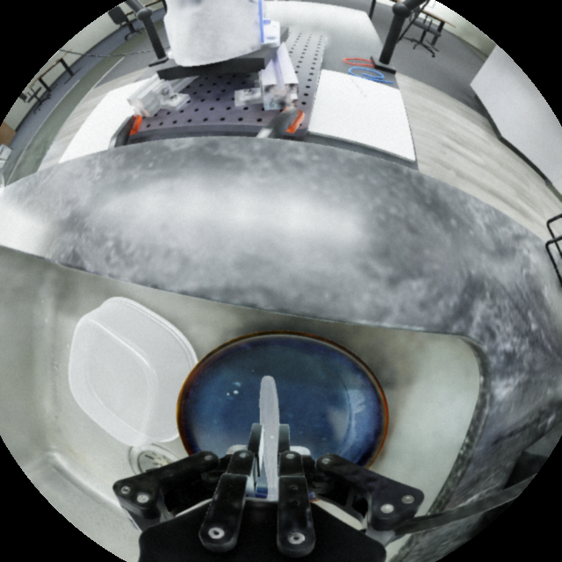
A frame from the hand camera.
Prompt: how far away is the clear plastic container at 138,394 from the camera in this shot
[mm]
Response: 157 millimetres

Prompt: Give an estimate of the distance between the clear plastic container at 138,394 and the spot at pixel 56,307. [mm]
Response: 252 millimetres

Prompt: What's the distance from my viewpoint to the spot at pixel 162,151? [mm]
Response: 99 millimetres

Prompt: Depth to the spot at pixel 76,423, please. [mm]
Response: 197 millimetres

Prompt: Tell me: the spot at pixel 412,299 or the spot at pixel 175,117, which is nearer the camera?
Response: the spot at pixel 412,299

